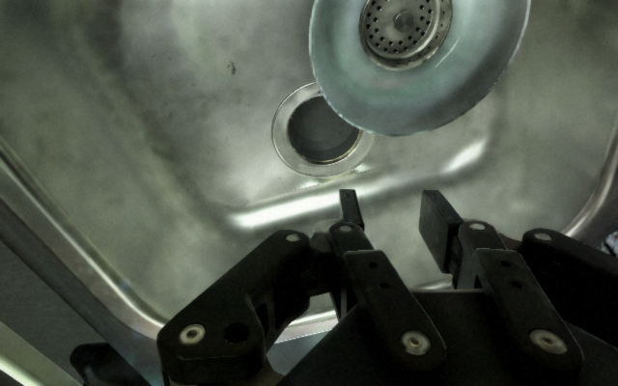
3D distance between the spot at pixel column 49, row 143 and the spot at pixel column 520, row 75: 412 millimeters
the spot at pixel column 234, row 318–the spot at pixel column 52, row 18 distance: 321 millimeters
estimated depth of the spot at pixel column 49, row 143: 266 millimeters
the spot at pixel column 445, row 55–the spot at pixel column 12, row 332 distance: 433 millimeters
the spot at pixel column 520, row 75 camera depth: 356 millimeters
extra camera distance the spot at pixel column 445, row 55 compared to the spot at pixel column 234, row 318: 279 millimeters
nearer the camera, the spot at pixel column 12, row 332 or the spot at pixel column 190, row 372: the spot at pixel column 190, row 372
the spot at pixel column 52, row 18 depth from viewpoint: 288 millimeters
